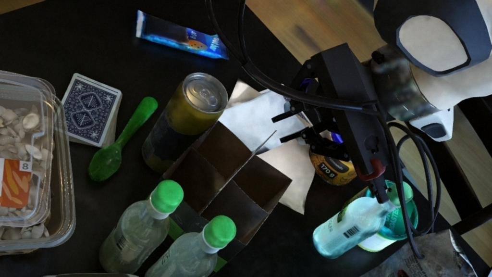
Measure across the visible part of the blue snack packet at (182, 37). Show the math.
Real size: about 14.4 cm
Edges: (136, 23), (228, 51)
Size in pixels = sqrt((228 - 136)^2 + (51 - 23)^2) = 96 px
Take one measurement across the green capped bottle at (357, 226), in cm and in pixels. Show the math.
Real size: about 4.6 cm
Edges: (344, 208), (366, 238)
Size in pixels = sqrt((366 - 344)^2 + (238 - 208)^2) = 37 px
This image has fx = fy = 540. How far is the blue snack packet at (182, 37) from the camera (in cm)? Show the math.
Distance = focal length * real size / size in pixels = 540 * 14.4 / 96 = 81.0 cm
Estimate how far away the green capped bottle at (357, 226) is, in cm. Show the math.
Distance = focal length * real size / size in pixels = 540 * 4.6 / 37 = 67.1 cm
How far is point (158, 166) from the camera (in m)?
0.666
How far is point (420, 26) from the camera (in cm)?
45.8
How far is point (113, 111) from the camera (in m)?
0.687
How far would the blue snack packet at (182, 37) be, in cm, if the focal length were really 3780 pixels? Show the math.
Distance = focal length * real size / size in pixels = 3780 * 14.4 / 96 = 567.0 cm
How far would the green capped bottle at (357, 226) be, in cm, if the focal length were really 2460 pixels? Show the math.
Distance = focal length * real size / size in pixels = 2460 * 4.6 / 37 = 305.8 cm
